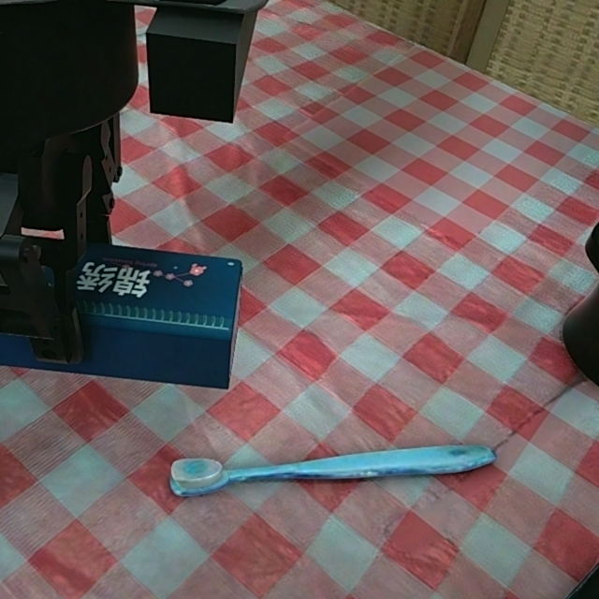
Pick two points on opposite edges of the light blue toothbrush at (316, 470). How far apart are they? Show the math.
Physical size ~ 18.0 cm
Edges: (170, 478), (492, 462)
Size in the image = sqrt((492 - 170)**2 + (478 - 462)**2) = 322 px
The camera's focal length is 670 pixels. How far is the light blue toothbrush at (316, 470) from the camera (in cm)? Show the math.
Distance from the camera = focal length * physical size / size in the image = 670 * 18.0 / 322 = 37.5 cm
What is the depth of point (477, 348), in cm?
45.3
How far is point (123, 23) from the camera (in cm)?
22.1
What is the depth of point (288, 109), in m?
0.639
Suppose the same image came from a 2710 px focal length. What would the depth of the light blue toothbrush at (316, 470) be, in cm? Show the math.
Distance from the camera = focal length * physical size / size in the image = 2710 * 18.0 / 322 = 151.5 cm
